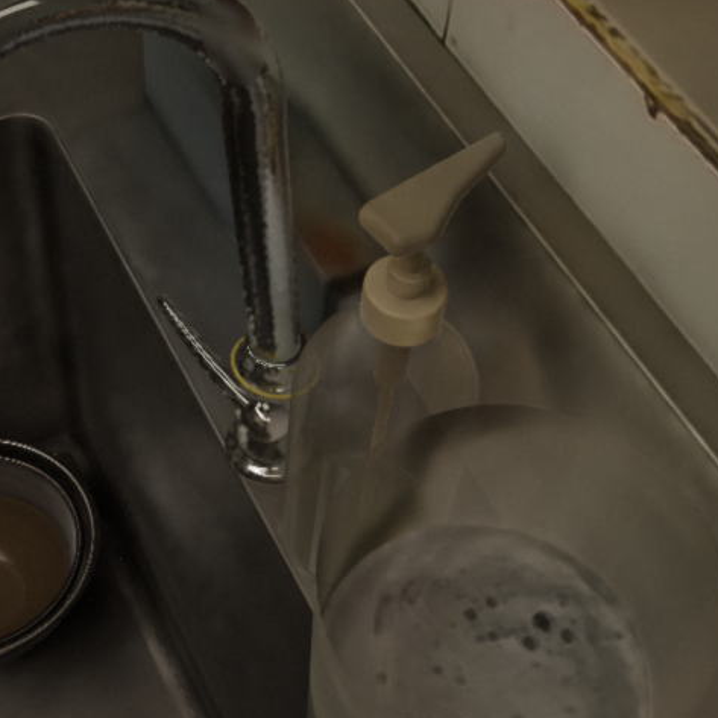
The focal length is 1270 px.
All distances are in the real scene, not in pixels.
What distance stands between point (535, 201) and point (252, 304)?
0.394 ft

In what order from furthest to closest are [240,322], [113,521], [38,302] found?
[113,521]
[38,302]
[240,322]

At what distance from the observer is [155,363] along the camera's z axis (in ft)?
2.249

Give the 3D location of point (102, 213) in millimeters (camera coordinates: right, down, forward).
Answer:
(-140, -80, 698)

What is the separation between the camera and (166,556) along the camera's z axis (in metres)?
0.844

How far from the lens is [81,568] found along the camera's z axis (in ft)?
2.873

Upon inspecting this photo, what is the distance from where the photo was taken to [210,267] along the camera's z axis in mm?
681

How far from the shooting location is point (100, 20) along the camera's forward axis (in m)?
0.366

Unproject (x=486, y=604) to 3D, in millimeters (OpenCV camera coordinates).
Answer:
(51, 99, 509)

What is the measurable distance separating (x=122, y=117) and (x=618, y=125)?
372 millimetres

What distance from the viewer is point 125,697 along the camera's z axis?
874 millimetres

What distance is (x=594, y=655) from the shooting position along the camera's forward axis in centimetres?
49.9

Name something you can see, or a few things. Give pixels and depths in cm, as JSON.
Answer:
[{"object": "translucent plastic container", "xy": [492, 620], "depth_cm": 50.6}, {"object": "chrome faucet lever", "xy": [264, 422], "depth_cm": 55.3}]

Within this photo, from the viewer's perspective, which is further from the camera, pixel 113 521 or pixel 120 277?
pixel 113 521

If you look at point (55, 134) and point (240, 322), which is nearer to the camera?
point (240, 322)

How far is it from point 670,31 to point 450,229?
5.35 inches

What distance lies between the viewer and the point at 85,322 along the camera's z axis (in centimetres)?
83.0

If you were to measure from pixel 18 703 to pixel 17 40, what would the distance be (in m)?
0.617
